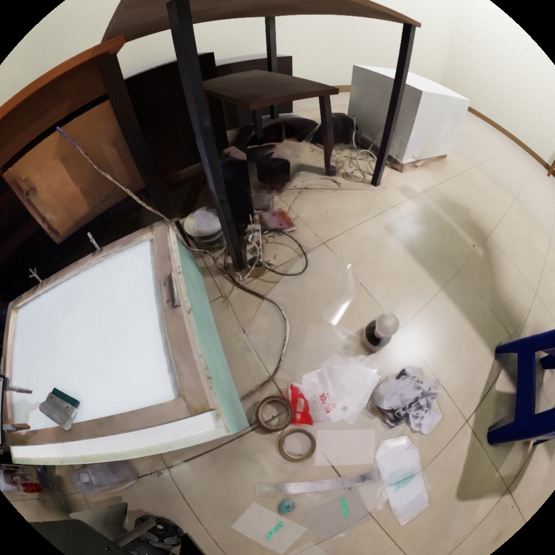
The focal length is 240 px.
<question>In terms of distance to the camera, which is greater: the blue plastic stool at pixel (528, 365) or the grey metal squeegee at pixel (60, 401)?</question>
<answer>The blue plastic stool.</answer>
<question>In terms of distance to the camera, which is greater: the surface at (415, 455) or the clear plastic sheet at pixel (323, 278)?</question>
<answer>The clear plastic sheet at pixel (323, 278).</answer>
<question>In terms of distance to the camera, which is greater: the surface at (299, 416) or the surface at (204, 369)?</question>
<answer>The surface at (299, 416).</answer>
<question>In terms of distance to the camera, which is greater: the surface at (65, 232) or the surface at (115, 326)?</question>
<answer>The surface at (65, 232).</answer>
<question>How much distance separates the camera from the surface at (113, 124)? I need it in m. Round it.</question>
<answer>0.44m.</answer>
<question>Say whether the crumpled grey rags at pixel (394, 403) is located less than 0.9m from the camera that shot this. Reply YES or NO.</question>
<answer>YES.</answer>
